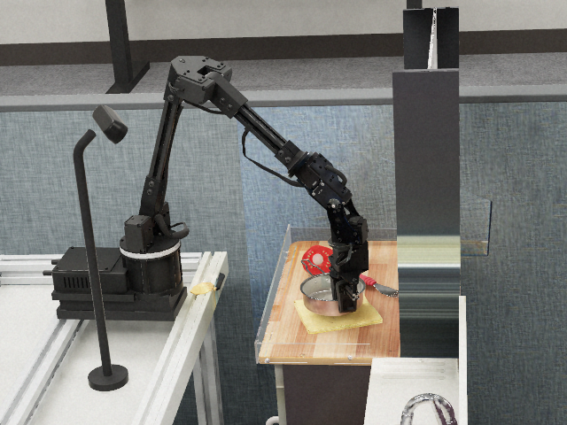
<question>So how far away from us is the silver metal pot at (322,301) in this picture, in centimeters?</question>
<answer>179 cm</answer>
<question>camera to the spot at pixel (78,225) distance pls
Report lengths in centimeters.</question>
<answer>222 cm</answer>
<question>How far off is the spot at pixel (425,128) from whoever took this picture, in centimeters?</question>
<answer>157 cm</answer>
<question>Measured from the camera, is the spot at pixel (157,307) farther than the spot at pixel (13,196)?</question>
<answer>no</answer>
<question>Would the spot at pixel (59,243) be more than 120 cm from the camera in this shot?</question>
<answer>yes</answer>
